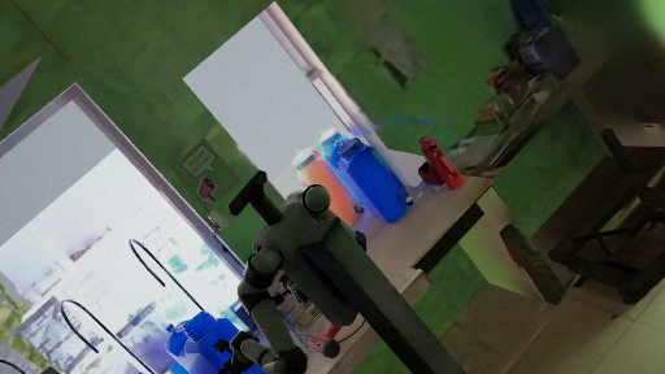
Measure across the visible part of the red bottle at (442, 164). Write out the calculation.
True size ≈ 27.4 cm
Endpoints: (422, 137), (458, 186)
Size in pixels = √((458 - 422)² + (186 - 137)²) = 61 px
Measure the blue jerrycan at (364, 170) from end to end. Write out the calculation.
True size ≈ 44.5 cm
Endpoints: (341, 141), (402, 216)
Size in pixels = √((402 - 341)² + (216 - 141)²) = 97 px
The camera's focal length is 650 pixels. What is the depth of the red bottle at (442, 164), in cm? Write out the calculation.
Distance from the camera = focal length · true size / size in pixels = 650 · 27.4 / 61 = 292.0 cm
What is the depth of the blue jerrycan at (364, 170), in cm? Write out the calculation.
Distance from the camera = focal length · true size / size in pixels = 650 · 44.5 / 97 = 298.2 cm
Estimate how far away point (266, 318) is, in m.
1.924
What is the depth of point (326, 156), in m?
3.216
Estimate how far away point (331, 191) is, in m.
3.229
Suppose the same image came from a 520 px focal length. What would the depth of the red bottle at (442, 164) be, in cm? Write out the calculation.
Distance from the camera = focal length · true size / size in pixels = 520 · 27.4 / 61 = 233.6 cm
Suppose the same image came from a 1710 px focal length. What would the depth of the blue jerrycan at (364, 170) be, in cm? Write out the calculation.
Distance from the camera = focal length · true size / size in pixels = 1710 · 44.5 / 97 = 784.5 cm
